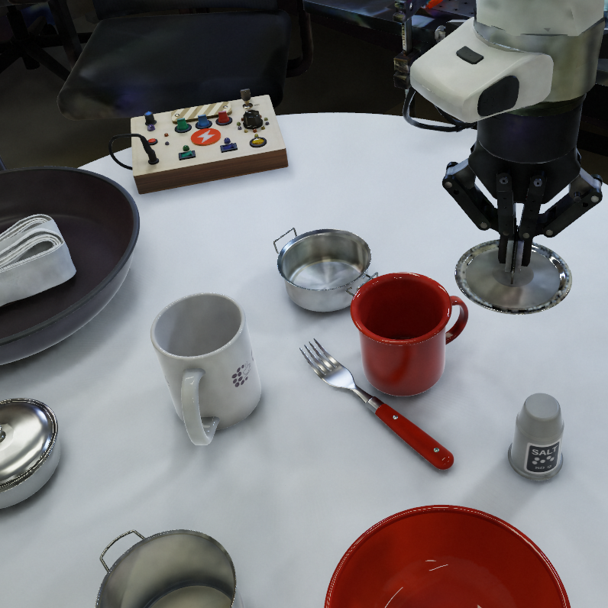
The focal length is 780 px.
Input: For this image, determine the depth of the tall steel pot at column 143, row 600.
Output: 614 millimeters
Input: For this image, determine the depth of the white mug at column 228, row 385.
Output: 694 millimeters
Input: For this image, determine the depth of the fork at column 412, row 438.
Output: 682 millimeters
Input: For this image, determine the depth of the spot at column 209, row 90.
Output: 1701 millimeters
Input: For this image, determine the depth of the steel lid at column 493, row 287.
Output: 652 millimeters
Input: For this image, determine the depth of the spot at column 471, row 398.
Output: 719 millimeters
